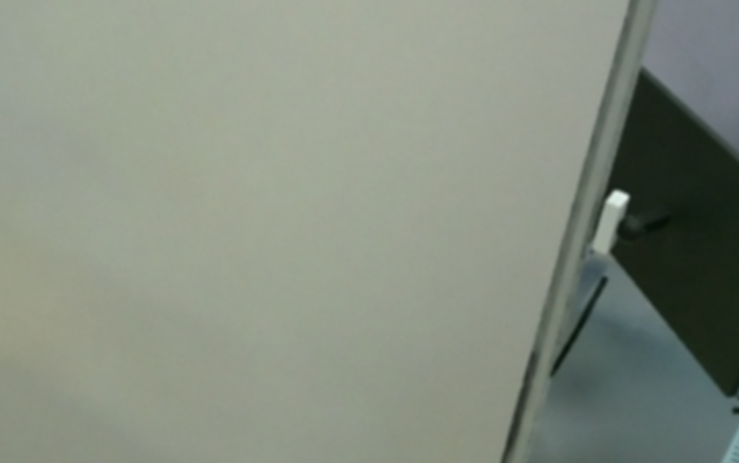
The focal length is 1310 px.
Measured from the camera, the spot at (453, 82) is 1.2m away.
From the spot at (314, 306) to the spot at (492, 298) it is 0.2m.
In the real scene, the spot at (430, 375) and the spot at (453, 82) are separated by 0.3m, point to point.
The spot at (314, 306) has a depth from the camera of 1.4m.
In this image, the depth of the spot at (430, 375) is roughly 1.4m.
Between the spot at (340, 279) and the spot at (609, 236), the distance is 0.3m.
